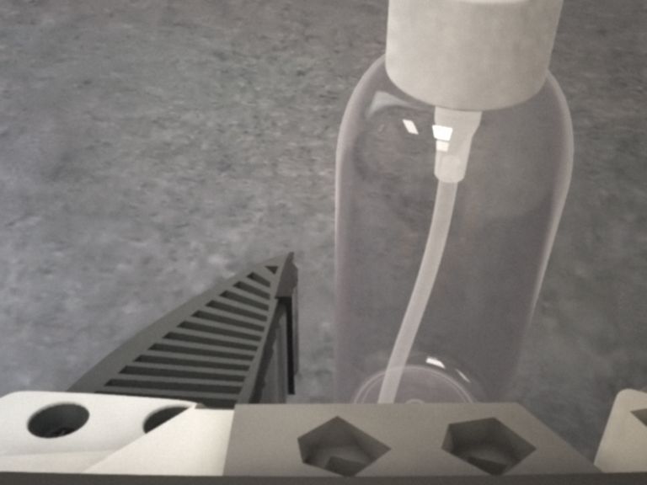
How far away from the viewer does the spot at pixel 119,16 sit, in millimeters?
roughly 321 mm

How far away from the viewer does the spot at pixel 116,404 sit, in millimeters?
roughly 72 mm

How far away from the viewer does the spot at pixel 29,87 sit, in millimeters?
roughly 279 mm

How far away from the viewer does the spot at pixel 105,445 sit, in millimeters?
roughly 66 mm

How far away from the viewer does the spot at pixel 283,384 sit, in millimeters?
roughly 103 mm

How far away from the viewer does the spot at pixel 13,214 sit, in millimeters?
roughly 227 mm

